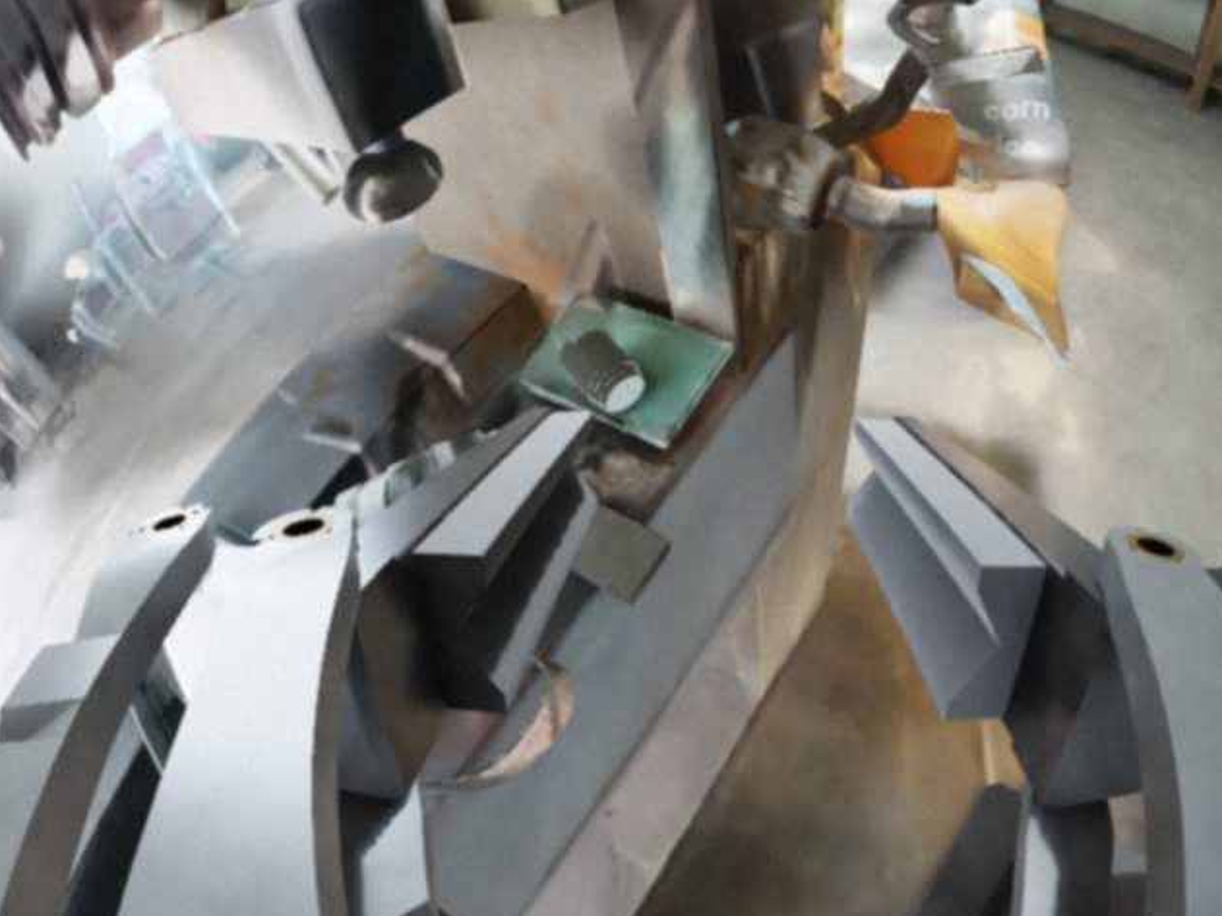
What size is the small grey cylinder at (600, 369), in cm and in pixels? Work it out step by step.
Physical span: about 4.9 cm
Edges: (573, 343), (633, 402)
Span in pixels = sqrt((633 - 573)^2 + (402 - 343)^2) = 84 px
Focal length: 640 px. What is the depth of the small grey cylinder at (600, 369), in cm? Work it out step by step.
Depth = focal length * physical span / span in pixels = 640 * 4.9 / 84 = 37.3 cm
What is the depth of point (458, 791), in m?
0.279
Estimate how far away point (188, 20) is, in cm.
15.4
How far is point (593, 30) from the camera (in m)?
0.240
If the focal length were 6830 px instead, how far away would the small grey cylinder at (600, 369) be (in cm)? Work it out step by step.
Depth = focal length * physical span / span in pixels = 6830 * 4.9 / 84 = 398.4 cm
